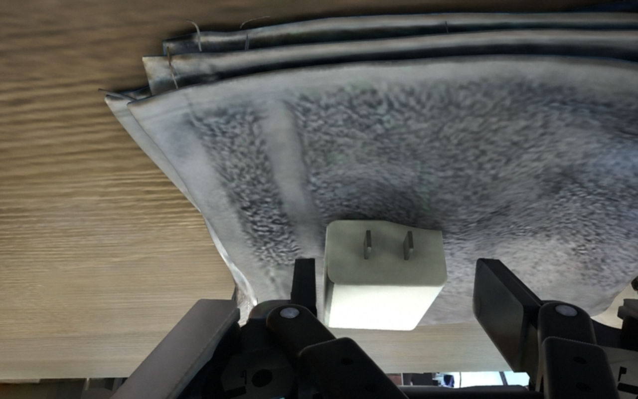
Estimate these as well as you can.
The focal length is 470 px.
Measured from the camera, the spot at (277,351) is 11.4cm away.
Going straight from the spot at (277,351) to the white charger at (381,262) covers 4.8cm.
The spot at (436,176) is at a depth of 12.8cm.
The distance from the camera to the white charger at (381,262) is 14.7cm.
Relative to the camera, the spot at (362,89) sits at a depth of 10.6cm.
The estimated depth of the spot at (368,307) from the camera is 16.1cm.
